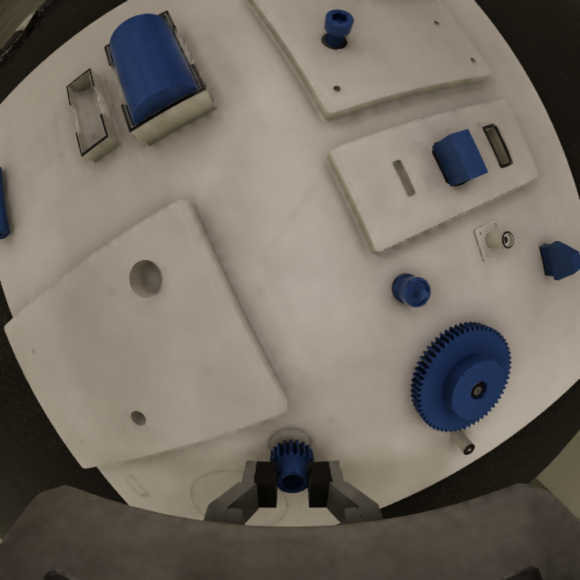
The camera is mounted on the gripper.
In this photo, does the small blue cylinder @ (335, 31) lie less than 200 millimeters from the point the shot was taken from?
yes

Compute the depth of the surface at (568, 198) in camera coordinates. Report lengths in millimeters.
126 millimeters

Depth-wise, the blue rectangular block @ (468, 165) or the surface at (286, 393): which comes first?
the blue rectangular block @ (468, 165)

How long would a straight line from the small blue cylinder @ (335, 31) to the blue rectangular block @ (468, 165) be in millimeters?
83 millimeters

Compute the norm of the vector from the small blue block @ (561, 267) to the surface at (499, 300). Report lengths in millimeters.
45 millimeters

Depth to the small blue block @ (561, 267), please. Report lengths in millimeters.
115 millimeters

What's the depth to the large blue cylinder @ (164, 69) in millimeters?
89 millimeters

